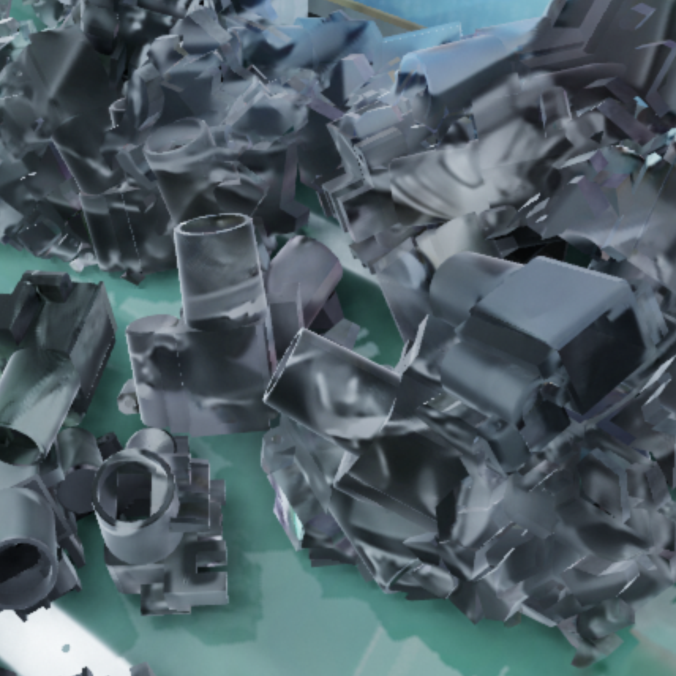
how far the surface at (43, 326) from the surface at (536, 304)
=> Best guess: 18.1 centimetres.
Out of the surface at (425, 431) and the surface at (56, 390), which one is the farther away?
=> I think the surface at (56, 390).
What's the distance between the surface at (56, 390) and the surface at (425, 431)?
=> It comes to 13.6 centimetres.
